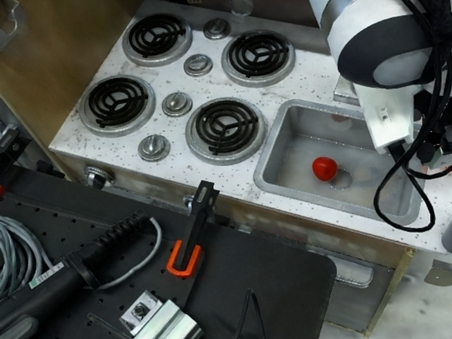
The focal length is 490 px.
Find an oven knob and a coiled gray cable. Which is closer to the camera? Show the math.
Oven knob: at (95, 177), depth ≈ 82.6 cm
Coiled gray cable: at (10, 257), depth ≈ 51.8 cm
Comparison: 51.8 < 82.6
Closer to the camera: coiled gray cable
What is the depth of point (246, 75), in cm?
84.9
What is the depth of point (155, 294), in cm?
51.6
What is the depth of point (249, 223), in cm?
81.7
